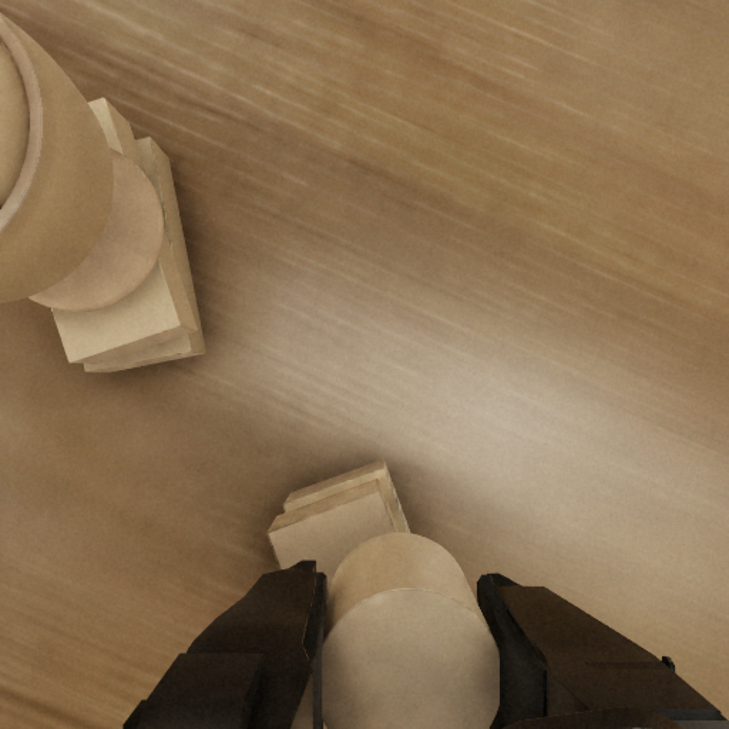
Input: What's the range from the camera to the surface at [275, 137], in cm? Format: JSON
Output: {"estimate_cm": 16.9}
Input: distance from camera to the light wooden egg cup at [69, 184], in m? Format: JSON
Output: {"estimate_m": 0.089}
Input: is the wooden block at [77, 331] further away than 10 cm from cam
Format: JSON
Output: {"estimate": true}
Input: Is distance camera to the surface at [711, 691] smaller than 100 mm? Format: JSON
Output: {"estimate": false}
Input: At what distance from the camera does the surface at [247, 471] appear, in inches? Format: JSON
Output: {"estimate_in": 6.6}
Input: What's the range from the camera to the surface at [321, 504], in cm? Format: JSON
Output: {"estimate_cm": 14.4}
